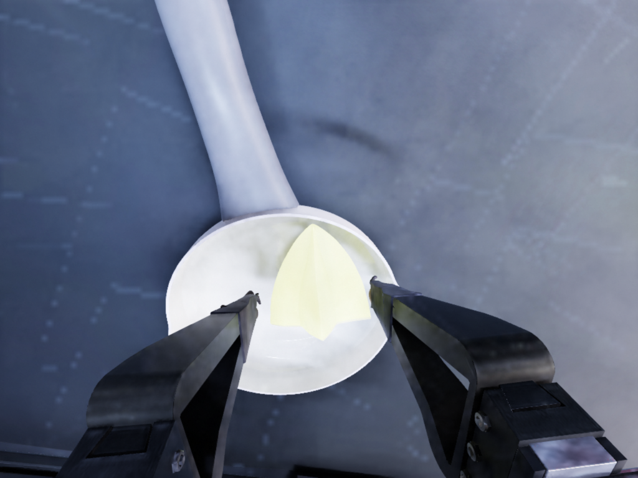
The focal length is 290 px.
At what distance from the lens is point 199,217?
0.151 m

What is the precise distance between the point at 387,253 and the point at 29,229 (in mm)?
192

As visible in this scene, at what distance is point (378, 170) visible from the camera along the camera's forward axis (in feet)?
0.489

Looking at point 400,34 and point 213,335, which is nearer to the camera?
point 213,335

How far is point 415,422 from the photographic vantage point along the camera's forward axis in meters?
0.246

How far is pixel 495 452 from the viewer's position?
0.067 m

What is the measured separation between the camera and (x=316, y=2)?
0.117 meters

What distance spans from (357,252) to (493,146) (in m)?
0.090

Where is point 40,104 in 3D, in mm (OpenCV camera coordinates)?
(-121, -58, 124)

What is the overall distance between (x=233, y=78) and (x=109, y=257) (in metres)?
0.124

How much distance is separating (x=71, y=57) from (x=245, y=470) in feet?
1.040

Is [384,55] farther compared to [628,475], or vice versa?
[384,55]

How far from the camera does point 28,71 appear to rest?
4.65 inches

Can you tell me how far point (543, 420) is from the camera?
0.202 ft

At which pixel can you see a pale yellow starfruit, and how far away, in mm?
(305,273), 137 mm

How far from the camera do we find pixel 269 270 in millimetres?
165

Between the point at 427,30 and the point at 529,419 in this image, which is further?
the point at 427,30

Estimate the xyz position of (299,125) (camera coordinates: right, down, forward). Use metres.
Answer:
(-0.009, -0.054, 0.136)
